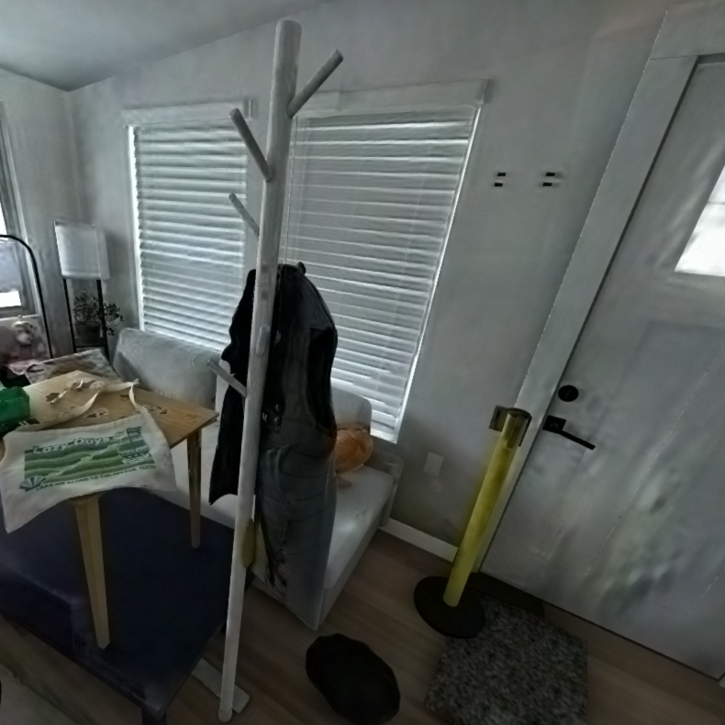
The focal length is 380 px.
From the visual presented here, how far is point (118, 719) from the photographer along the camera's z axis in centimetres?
93.2

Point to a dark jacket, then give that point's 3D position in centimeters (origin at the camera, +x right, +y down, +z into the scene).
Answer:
(299, 554), at (-15.8, 46.6, 83.4)

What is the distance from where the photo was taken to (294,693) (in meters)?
1.170

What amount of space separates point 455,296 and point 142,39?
6.090 feet

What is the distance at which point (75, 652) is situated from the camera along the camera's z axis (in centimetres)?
75.5

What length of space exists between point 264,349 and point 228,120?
1.730m

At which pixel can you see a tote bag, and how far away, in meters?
[111, 451], 0.780 meters

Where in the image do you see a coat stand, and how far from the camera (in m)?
(272,184), 0.662 m

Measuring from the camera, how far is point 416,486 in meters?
1.976

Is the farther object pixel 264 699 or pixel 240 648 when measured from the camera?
pixel 240 648

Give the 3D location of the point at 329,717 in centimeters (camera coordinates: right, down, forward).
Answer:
(-11.7, 120.9, 113.7)

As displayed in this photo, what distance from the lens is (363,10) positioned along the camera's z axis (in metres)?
1.642

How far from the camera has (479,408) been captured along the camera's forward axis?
1795 mm

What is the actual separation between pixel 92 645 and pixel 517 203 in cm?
196.4

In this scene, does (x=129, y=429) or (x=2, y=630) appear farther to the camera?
(x=2, y=630)

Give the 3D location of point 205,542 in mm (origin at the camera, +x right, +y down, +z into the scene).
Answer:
(-576, 662, 1201)

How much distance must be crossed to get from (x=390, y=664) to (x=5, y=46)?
3.263 metres

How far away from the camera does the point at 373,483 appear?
1778 mm

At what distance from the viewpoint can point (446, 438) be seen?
1871 millimetres

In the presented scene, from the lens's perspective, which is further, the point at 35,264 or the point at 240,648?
the point at 35,264
